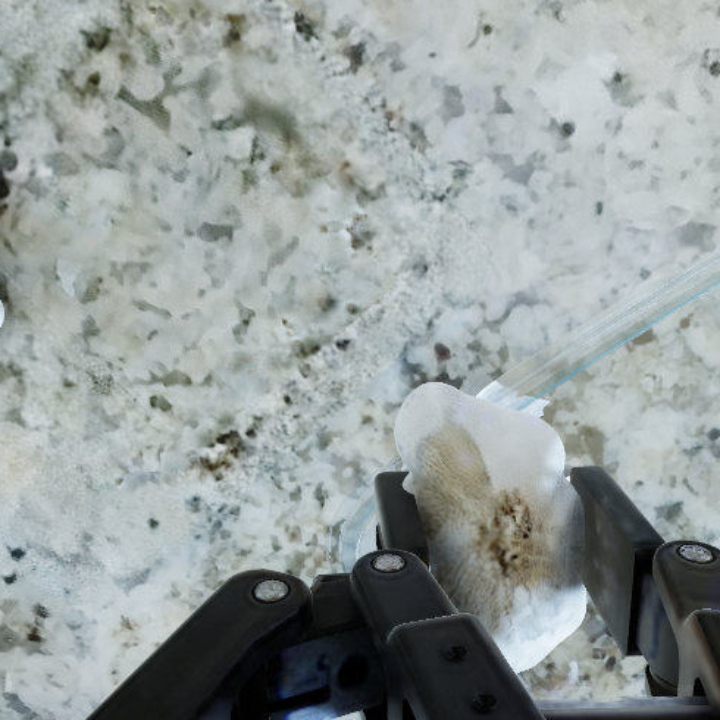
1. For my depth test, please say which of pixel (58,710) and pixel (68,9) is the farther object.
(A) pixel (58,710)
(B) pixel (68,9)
(A) pixel (58,710)
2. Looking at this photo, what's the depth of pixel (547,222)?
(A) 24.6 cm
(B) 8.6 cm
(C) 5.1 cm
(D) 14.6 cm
(A) 24.6 cm
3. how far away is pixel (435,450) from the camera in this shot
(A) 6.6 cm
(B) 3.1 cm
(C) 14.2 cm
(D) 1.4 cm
(C) 14.2 cm
